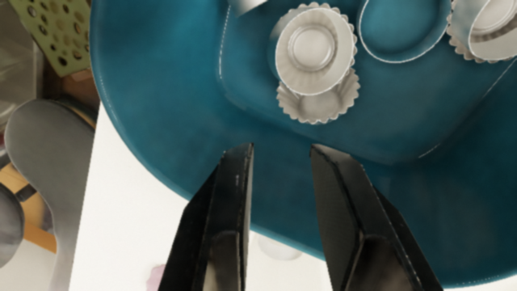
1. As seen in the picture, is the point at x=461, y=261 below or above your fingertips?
Below
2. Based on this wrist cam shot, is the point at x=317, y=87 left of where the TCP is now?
No
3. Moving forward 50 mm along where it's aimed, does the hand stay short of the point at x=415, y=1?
Yes
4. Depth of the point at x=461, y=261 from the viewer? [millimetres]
165 mm
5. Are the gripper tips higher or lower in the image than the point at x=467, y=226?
Higher
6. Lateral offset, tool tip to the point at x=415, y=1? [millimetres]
Right by 83 mm
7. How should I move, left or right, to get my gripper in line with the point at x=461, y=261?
Right
